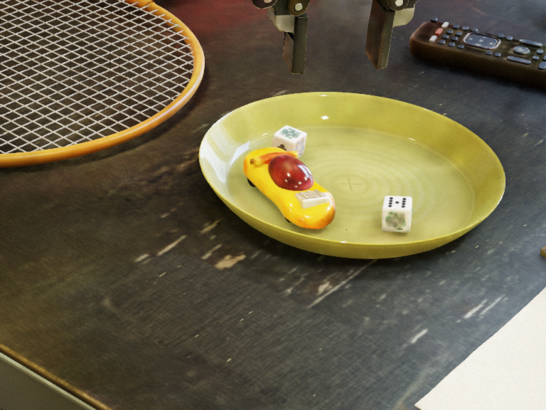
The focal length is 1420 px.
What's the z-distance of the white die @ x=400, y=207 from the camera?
812 mm

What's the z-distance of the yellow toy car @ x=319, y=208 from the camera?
815 mm

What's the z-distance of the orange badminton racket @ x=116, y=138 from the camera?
880 mm

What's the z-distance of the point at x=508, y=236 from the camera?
834 mm

